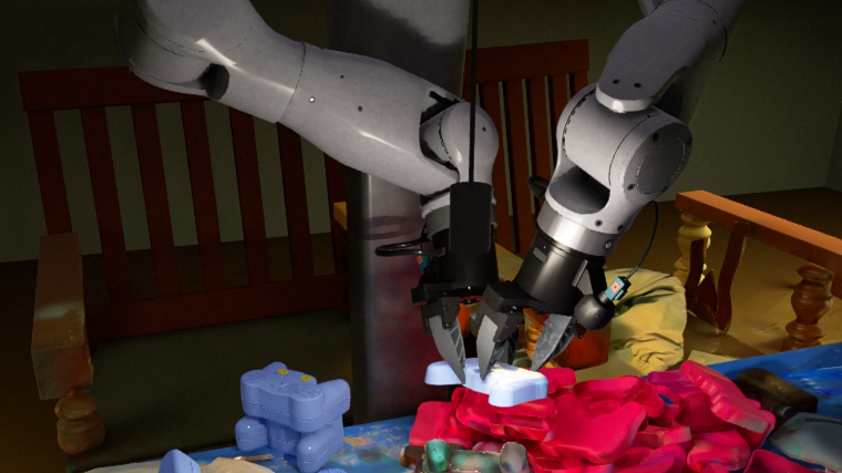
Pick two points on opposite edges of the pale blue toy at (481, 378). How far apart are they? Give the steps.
Real size ≈ 12.6 cm
Opposite edges: (429, 364), (545, 397)
Size in pixels = √((545 - 429)² + (397 - 364)²) = 121 px
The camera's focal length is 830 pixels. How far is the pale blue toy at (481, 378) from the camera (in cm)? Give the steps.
Distance from the camera = focal length · real size / size in pixels = 830 · 12.6 / 121 = 86.4 cm
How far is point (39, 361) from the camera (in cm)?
123.0
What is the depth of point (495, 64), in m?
1.98
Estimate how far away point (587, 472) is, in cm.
91.6
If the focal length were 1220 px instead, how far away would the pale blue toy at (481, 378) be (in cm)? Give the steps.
Distance from the camera = focal length · real size / size in pixels = 1220 · 12.6 / 121 = 127.0 cm
